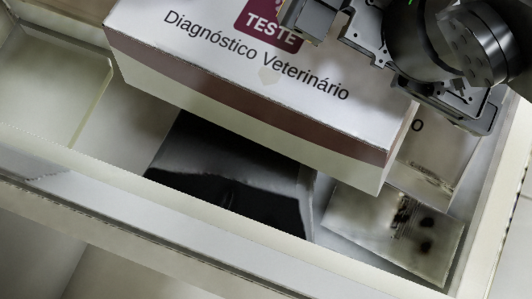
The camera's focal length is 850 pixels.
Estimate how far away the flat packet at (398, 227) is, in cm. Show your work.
Actual size ~ 11.3 cm
Opposite edges: (332, 194), (454, 256)
Size in pixels = sqrt((454 - 332)**2 + (256 - 194)**2) = 137 px
Depth = focal length * actual size / size in pixels = 850 * 11.3 / 137 = 70.1 cm
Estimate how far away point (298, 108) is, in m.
0.547
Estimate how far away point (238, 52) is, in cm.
56.4
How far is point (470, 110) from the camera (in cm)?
50.2
